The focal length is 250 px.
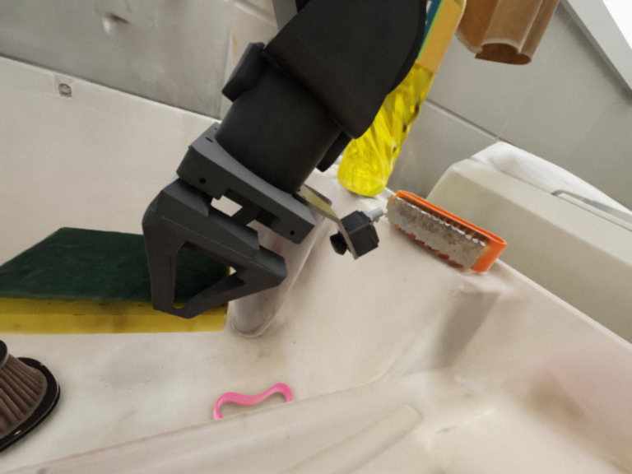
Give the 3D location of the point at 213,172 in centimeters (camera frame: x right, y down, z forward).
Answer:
(-4.1, -2.6, 9.7)

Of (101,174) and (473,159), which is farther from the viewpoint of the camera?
(473,159)

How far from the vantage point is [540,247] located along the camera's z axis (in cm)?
27.0

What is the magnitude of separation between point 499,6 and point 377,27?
244 millimetres

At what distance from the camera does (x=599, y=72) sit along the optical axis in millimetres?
520

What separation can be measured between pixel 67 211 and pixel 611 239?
0.580 meters

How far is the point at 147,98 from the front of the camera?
28.0 centimetres

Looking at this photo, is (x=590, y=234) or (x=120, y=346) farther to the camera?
(x=120, y=346)

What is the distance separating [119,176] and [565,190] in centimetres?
54.0

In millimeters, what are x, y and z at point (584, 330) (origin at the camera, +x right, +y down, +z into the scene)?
(170, 59, 155)

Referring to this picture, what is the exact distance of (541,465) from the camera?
0.140m

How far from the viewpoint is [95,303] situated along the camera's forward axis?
0.125 meters

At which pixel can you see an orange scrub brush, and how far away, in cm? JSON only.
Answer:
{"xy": [452, 232], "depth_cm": 18.2}

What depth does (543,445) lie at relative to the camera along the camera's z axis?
15.4cm

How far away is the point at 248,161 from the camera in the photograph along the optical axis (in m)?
0.121

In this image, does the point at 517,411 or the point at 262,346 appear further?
the point at 262,346

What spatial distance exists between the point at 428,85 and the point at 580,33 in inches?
18.95

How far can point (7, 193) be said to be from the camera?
264 millimetres
